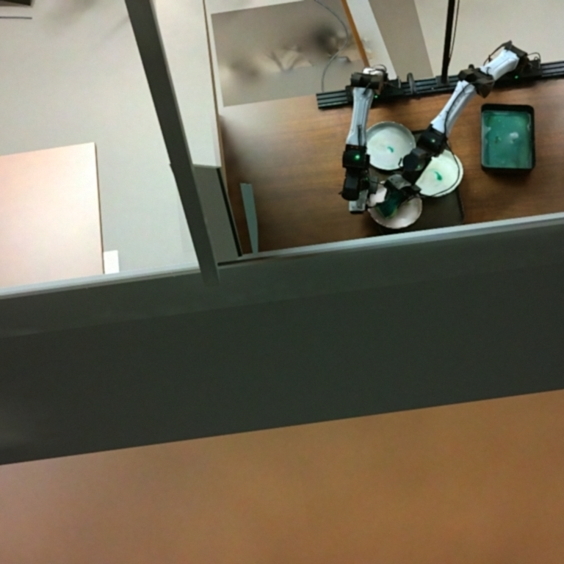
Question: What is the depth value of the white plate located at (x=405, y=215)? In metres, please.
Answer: approx. 3.43 m

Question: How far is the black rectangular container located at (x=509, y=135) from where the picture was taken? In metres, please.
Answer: approx. 3.56 m

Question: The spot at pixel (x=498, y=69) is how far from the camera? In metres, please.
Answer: approx. 3.41 m

